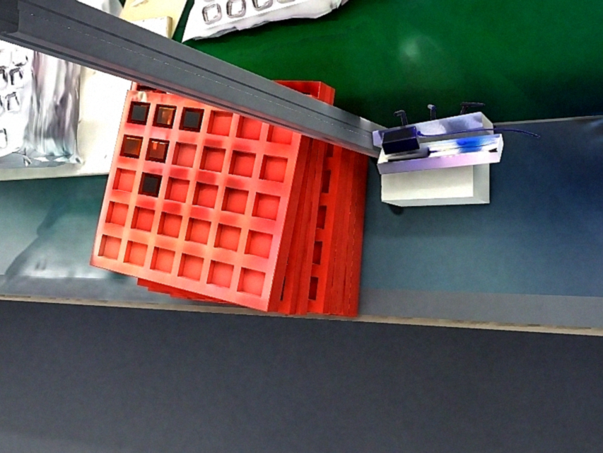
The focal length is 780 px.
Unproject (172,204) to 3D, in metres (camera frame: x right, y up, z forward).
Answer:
(-0.254, 0.044, 1.530)

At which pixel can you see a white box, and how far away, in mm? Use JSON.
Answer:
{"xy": [465, 136], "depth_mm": 1475}

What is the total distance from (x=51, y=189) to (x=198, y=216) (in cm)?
76.6

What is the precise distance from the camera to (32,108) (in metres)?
1.91

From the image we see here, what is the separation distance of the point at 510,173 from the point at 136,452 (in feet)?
6.21

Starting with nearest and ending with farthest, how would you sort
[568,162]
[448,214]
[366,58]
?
[568,162], [448,214], [366,58]

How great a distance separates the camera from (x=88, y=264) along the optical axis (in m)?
2.01

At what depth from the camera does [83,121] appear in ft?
6.66

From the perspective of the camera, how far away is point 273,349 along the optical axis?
2.58m

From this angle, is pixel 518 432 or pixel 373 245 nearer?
pixel 373 245

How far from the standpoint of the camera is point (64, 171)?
2.05m

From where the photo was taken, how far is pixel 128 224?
1.58 metres

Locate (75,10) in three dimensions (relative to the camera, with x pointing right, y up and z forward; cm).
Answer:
(-23.5, 22.3, 80.9)

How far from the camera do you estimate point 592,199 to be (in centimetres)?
143.2

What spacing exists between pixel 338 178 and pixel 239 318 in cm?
124.5

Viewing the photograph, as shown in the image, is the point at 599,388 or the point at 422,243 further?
the point at 599,388

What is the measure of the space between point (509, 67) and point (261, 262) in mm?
615

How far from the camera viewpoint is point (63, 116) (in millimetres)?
1971

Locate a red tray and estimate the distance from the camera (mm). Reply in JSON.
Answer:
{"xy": [211, 199], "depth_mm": 1505}
